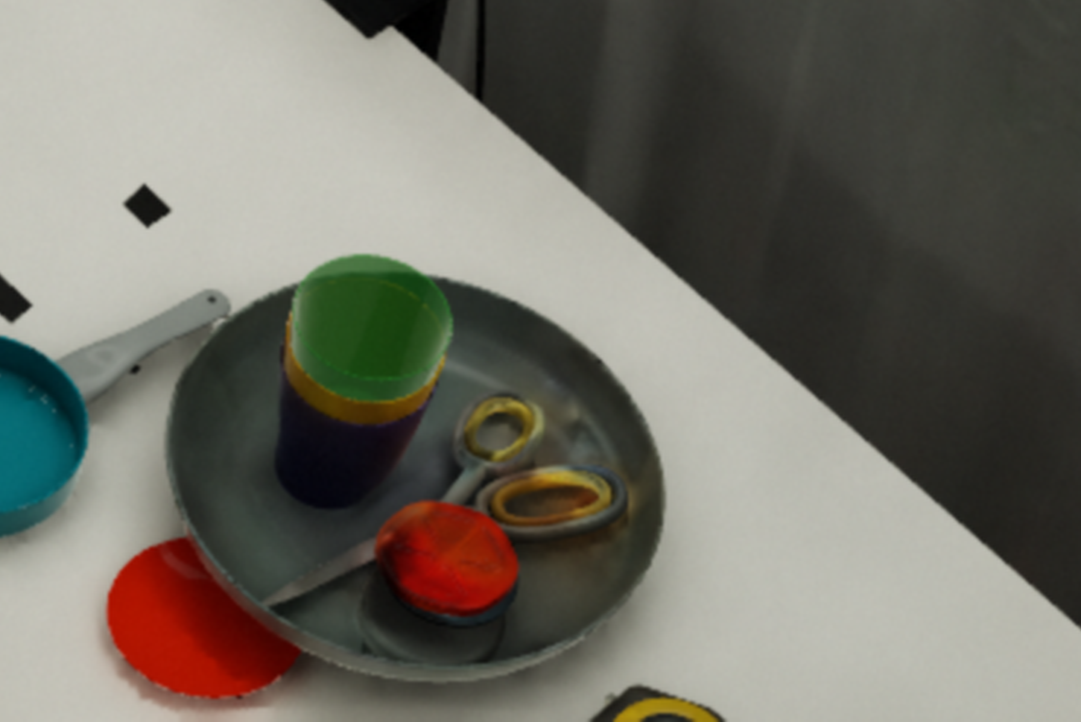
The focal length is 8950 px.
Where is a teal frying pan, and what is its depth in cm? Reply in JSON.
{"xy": [7, 428], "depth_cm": 439.6}
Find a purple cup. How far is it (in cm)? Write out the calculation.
Location: (308, 437)
Opposite edges: (277, 416), (405, 452)
Span in pixels = √((405 - 277)² + (452 - 416)²) = 133 px
Actual span ≈ 6.4 cm
Distance = focal length × actual span / span in pixels = 8950 × 6.4 / 133 = 430.7 cm
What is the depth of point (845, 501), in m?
4.42
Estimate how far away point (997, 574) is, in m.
4.39
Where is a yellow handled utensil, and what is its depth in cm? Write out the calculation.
Location: (579, 518)
Opposite edges: (453, 431), (616, 523)
Span in pixels = √((616 - 453)² + (523 - 431)²) = 187 px
Actual span ≈ 9.4 cm
Distance = focal length × actual span / span in pixels = 8950 × 9.4 / 187 = 449.9 cm
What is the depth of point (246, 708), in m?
4.30
